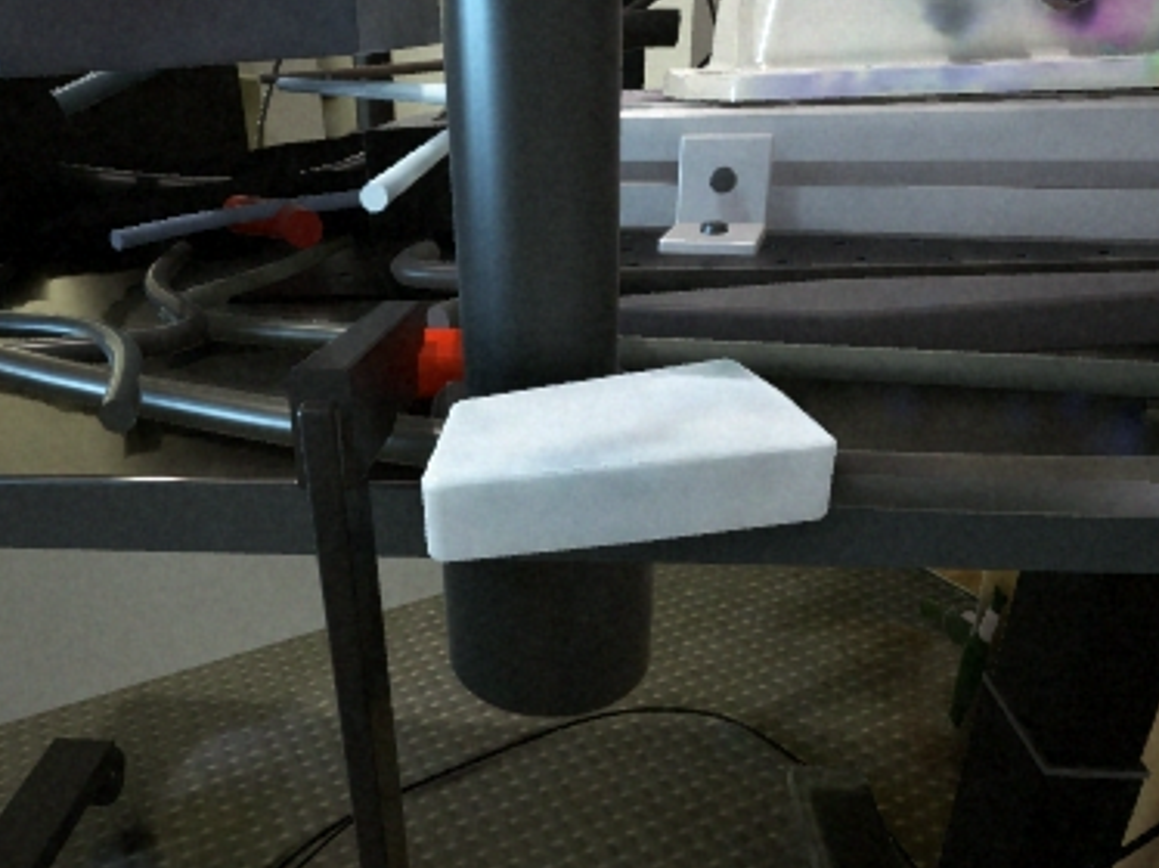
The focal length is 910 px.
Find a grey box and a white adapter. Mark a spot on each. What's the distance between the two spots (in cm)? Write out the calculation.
Grey box: pixel (317, 7), depth ≈ 23.4 cm
White adapter: pixel (522, 472), depth ≈ 14.1 cm
Difference in the image plane ≈ 12.7 cm
Depth difference = 23.4 − 14.1 = 9.3 cm
Total distance = √(difference in the image plane² + depth difference²) = √(12.7² + 9.3²) = 15.7 cm
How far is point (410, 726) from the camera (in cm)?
121.4
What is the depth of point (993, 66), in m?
0.308
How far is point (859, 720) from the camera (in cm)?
118.0
